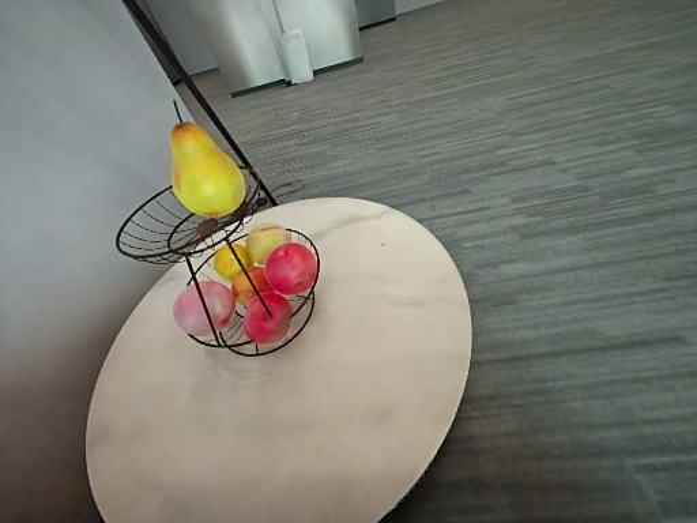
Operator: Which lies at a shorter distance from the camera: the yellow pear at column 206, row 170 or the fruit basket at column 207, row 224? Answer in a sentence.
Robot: The nearer to the camera, of the yellow pear at column 206, row 170 and the fruit basket at column 207, row 224, is the yellow pear.
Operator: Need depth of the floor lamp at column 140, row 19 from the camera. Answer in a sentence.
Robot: The floor lamp at column 140, row 19 appears at a camera distance of 530 millimeters.
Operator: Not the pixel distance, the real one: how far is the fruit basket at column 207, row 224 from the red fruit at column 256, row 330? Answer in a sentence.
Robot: The red fruit at column 256, row 330 lies at a distance from the fruit basket at column 207, row 224 of about 145 millimeters.
